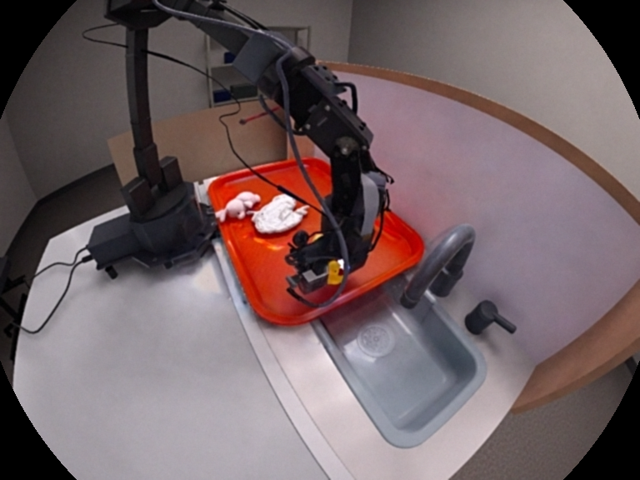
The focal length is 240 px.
[request] Is the pink plush animal at (231,208) set back farther from the camera than the tap knob at (472,321)?
[reply] Yes.
[request] For the point at (407,292) and the point at (373,377), whose distance to the camera is larger?
[reply] The point at (373,377).
[request] Find the distance between the pink plush animal at (231,208) and the point at (281,225).
[reply] 10.0 cm.
